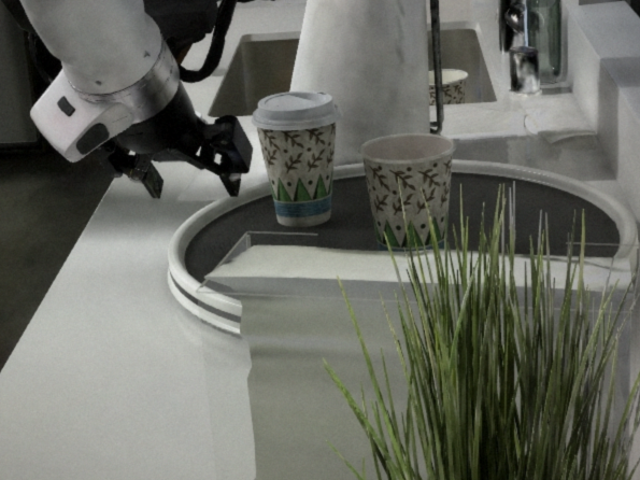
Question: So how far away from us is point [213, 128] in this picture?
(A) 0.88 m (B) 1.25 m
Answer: (B)

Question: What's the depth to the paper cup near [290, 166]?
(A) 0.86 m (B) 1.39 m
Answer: (B)

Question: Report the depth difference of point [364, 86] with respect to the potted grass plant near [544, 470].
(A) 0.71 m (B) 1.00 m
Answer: (B)

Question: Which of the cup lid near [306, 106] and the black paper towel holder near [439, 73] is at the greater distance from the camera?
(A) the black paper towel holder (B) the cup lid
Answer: (A)

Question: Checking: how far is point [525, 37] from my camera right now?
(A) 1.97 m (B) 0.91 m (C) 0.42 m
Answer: (A)

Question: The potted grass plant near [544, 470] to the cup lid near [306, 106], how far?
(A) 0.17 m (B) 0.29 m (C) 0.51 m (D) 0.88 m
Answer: (D)

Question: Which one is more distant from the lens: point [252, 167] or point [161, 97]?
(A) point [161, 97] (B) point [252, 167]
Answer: (B)

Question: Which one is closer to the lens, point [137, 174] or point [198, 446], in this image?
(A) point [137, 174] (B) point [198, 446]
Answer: (B)

